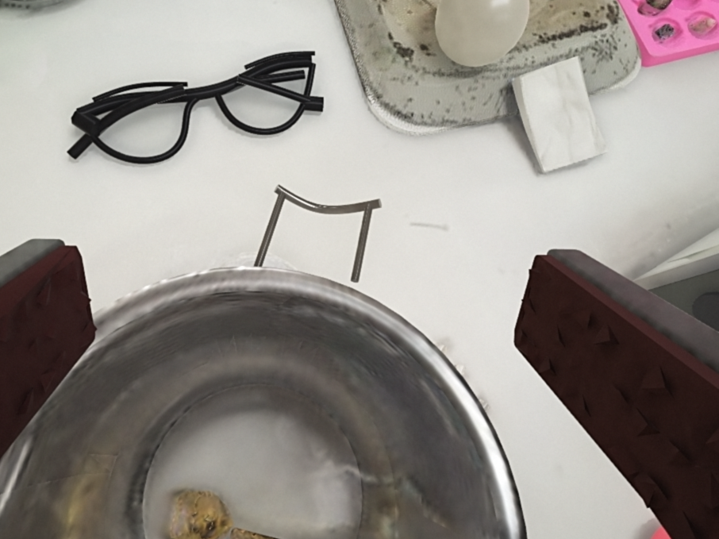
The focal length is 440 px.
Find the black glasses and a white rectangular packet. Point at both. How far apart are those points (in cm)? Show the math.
Black glasses: at (263, 91), depth: about 25.3 cm
White rectangular packet: at (544, 95), depth: about 25.8 cm
Difference in the image plane: about 16.2 cm
Depth difference = 25.8 - 25.3 = 0.5 cm
Straight-line distance = sqrt(difference in the image plane^2 + depth difference^2) = sqrt(16.2^2 + 0.5^2) = 16.2 cm
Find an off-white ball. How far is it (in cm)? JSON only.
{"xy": [479, 22], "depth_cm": 21.9}
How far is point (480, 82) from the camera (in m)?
0.258
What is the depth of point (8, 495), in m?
0.100
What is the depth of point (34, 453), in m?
0.106
